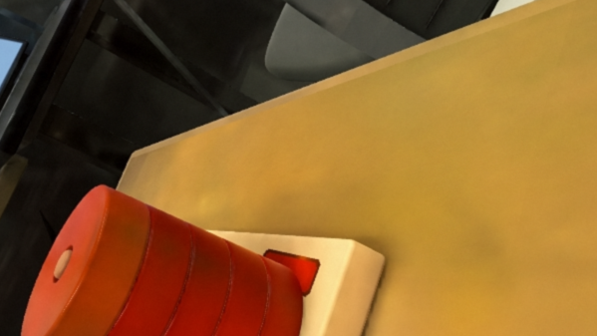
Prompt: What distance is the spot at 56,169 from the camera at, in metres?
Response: about 1.572 m

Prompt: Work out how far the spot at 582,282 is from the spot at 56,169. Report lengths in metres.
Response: about 1.589 m

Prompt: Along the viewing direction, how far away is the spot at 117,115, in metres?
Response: about 1.664 m

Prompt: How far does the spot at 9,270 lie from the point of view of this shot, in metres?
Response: about 1.495 m

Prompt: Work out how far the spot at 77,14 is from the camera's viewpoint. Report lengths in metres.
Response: about 1.008 m

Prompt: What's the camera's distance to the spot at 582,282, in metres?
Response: about 0.109 m

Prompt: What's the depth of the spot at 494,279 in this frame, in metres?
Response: about 0.125 m

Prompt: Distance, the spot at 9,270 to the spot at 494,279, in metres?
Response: about 1.547 m

